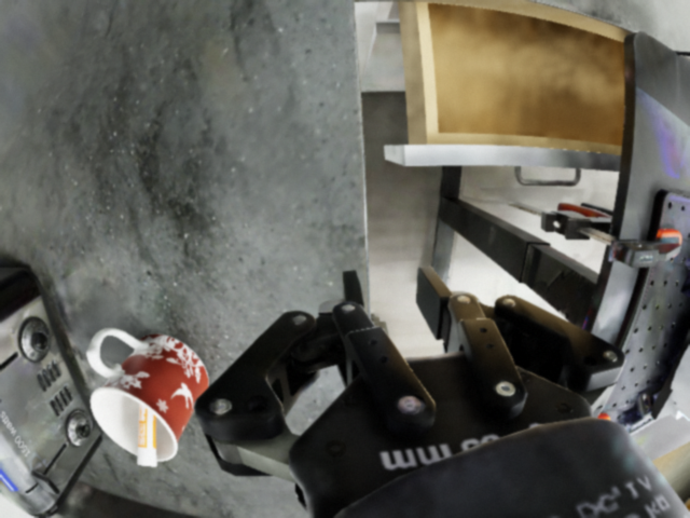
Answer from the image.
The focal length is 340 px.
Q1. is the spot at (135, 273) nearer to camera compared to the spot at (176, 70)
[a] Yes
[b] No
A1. [b] No

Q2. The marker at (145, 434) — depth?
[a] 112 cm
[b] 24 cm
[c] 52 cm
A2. [b] 24 cm

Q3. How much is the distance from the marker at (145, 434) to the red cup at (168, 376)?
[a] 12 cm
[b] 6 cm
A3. [b] 6 cm

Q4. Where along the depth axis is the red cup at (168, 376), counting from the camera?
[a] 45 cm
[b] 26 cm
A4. [b] 26 cm

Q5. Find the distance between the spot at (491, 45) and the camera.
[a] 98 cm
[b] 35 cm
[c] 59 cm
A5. [b] 35 cm

